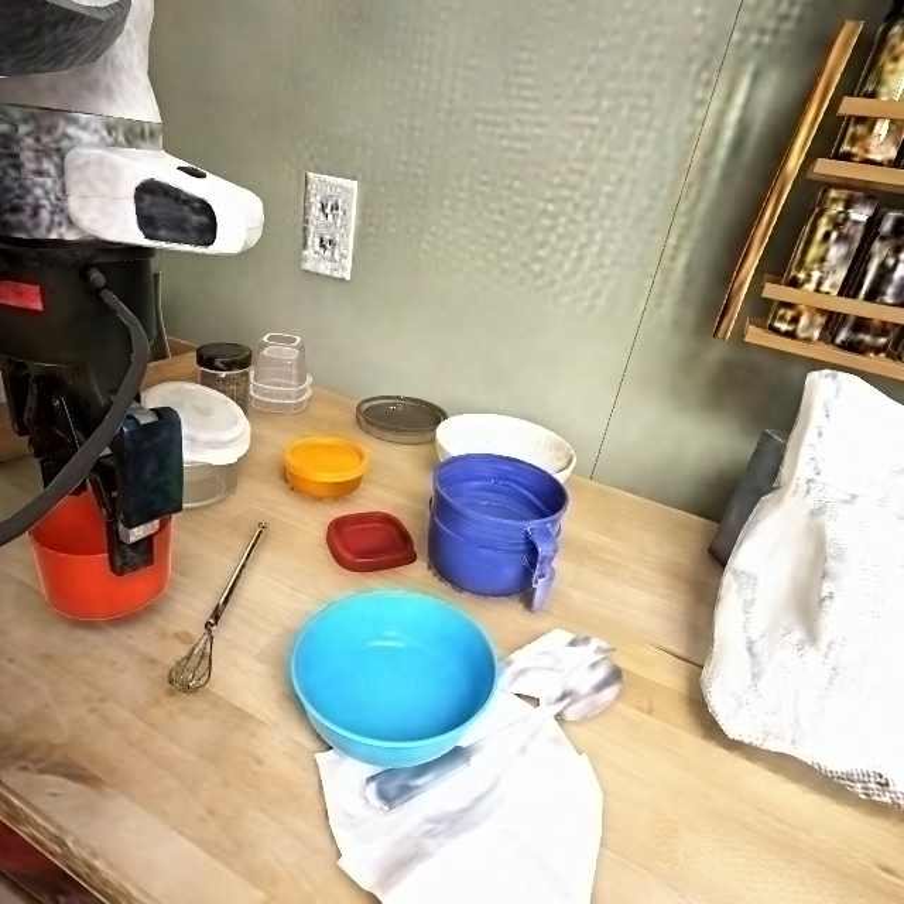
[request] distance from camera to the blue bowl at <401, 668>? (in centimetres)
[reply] 37.9 cm.
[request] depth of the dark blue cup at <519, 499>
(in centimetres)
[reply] 51.7 cm.
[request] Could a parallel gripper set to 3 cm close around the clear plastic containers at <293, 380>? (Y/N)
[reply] N.
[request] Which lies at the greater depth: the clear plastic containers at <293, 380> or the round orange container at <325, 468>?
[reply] The clear plastic containers.
